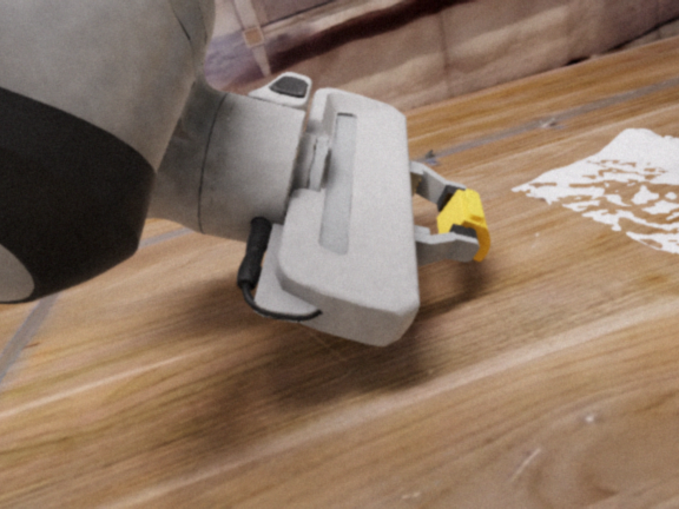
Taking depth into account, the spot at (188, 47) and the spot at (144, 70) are 3.4 cm apart.
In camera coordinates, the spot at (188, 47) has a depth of 18.3 cm.
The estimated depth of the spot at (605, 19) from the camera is 81.7 cm.
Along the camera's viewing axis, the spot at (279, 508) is 20.4 cm out.
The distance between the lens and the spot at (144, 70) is 15.6 cm.
